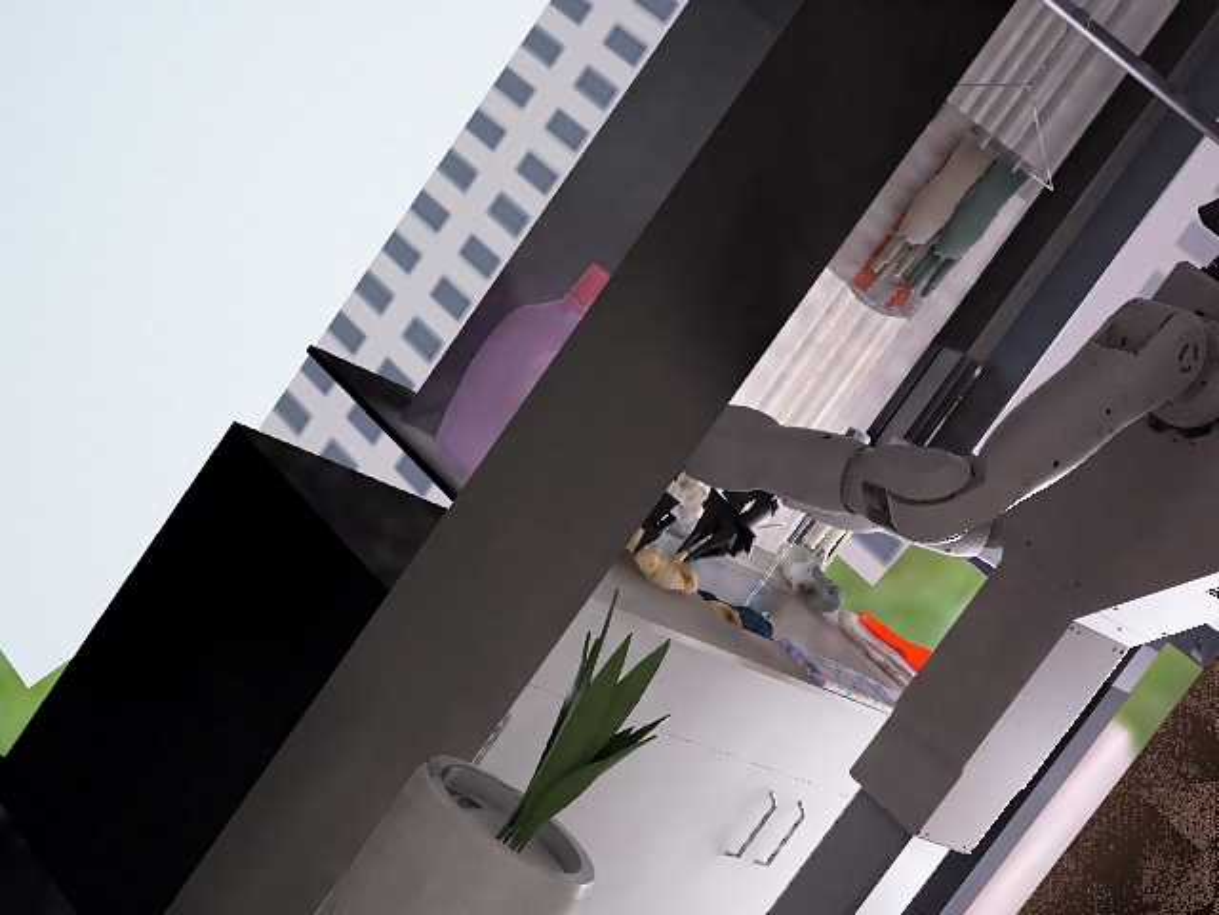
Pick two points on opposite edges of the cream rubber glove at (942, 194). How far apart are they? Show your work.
Actual span ≈ 24.2 cm
Endpoints: (878, 276), (980, 147)
Span in the image = √((980 - 878)² + (276 - 147)²) = 164 px
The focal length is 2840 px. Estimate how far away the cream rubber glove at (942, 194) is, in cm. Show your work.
Depth = focal length · actual span / span in the image = 2840 · 24.2 / 164 = 419.1 cm
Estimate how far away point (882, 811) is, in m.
4.134
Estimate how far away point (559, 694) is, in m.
3.968
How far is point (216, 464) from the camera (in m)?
4.180
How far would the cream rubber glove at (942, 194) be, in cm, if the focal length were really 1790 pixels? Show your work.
Depth = focal length · actual span / span in the image = 1790 · 24.2 / 164 = 264.1 cm
